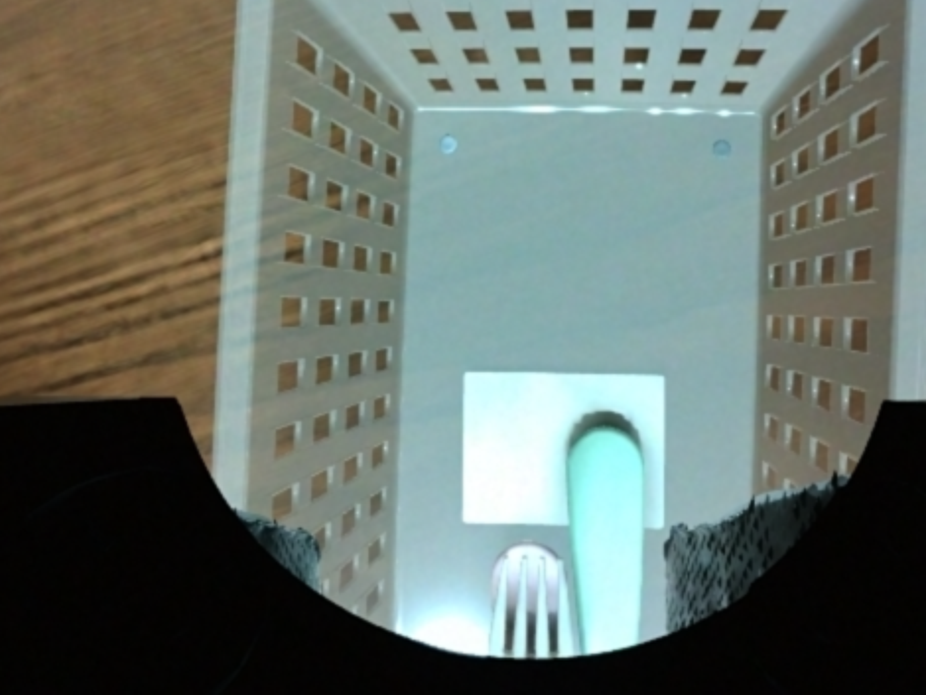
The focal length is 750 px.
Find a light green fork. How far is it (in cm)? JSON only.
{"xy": [594, 499], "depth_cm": 21.2}
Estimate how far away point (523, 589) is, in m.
0.208
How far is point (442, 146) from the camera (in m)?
0.225
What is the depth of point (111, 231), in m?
0.239
